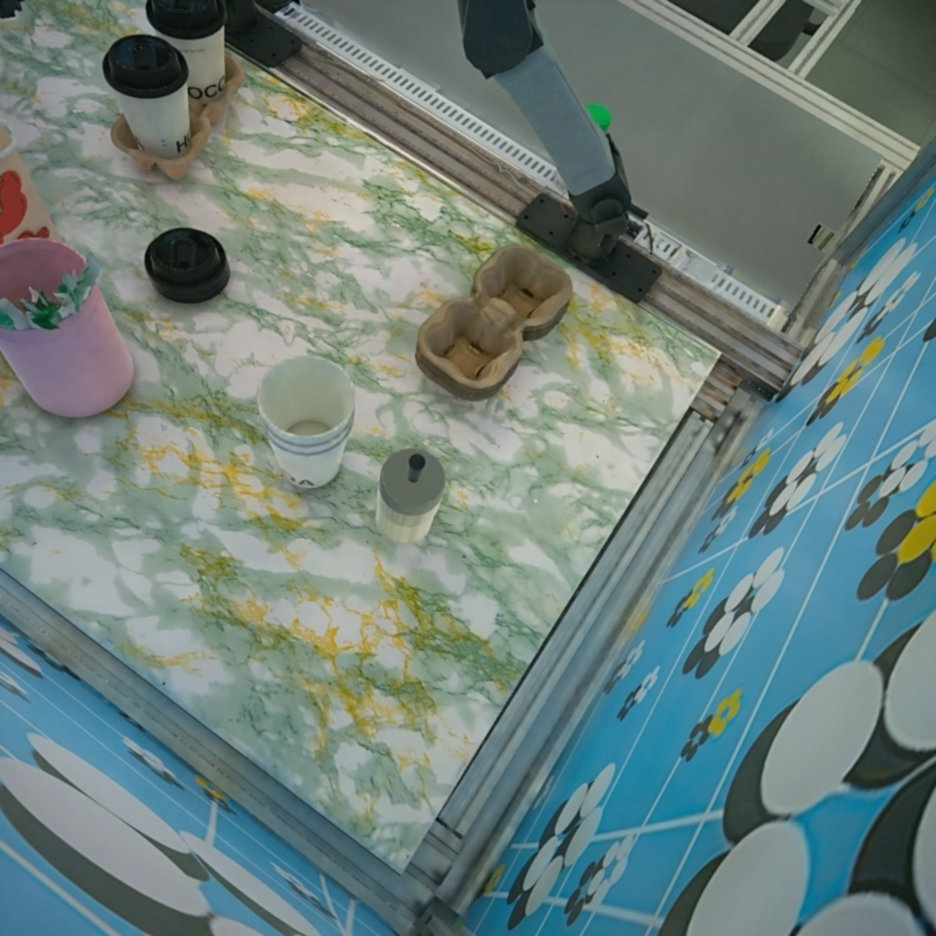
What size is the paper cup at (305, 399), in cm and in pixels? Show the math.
True span ~ 8.8 cm
Edge pixels: (257, 399), (355, 399)
Apparent span = 355 - 257 = 98 px
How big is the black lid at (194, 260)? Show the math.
True span ~ 9.1 cm
Edge pixels: (143, 260), (227, 260)
Apparent span = 227 - 143 = 84 px
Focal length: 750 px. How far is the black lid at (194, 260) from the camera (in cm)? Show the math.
Distance from the camera = focal length * true span / apparent span = 750 * 9.1 / 84 = 81.2 cm
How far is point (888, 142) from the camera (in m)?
1.220
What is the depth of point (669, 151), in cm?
111.7
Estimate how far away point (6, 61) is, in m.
0.985
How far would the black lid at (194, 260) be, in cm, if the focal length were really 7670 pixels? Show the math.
Distance from the camera = focal length * true span / apparent span = 7670 * 9.1 / 84 = 830.9 cm
